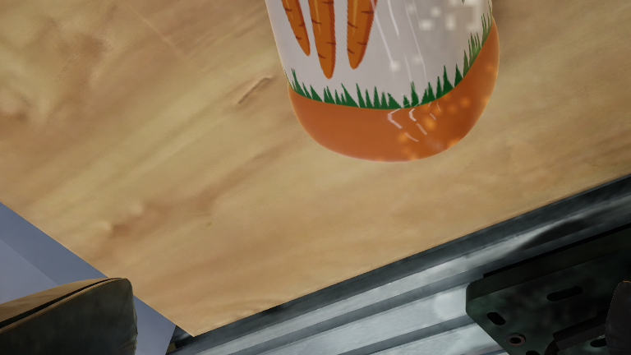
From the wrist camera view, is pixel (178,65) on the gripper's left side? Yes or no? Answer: Yes.
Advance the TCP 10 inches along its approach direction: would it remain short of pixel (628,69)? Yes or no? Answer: No.
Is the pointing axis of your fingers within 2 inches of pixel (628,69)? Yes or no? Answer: No.
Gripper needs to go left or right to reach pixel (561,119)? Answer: right
